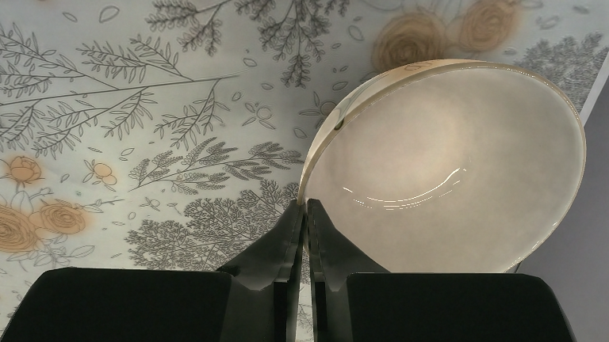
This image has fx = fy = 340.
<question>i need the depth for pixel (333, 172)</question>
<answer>18.9 centimeters</answer>
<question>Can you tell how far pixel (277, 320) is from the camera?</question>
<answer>7.0 centimeters</answer>
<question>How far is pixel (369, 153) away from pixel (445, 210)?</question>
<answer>5.6 centimeters</answer>
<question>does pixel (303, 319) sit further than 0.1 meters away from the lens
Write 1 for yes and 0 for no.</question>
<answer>1</answer>
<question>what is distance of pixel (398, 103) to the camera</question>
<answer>17.6 centimeters</answer>
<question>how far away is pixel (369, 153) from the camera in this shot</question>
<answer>19.0 centimeters</answer>
